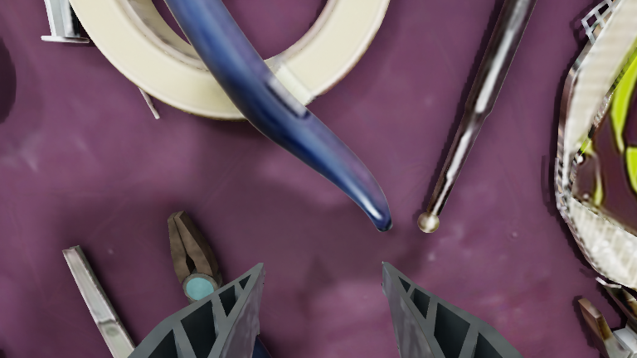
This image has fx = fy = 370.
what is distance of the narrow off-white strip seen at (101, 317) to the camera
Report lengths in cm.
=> 18.7
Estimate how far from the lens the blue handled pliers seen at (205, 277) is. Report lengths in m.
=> 0.173
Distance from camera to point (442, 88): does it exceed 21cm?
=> Nope
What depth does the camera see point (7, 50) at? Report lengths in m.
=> 0.150
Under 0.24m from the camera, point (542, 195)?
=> Yep
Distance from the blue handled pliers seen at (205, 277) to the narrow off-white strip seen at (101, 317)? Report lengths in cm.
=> 6.3
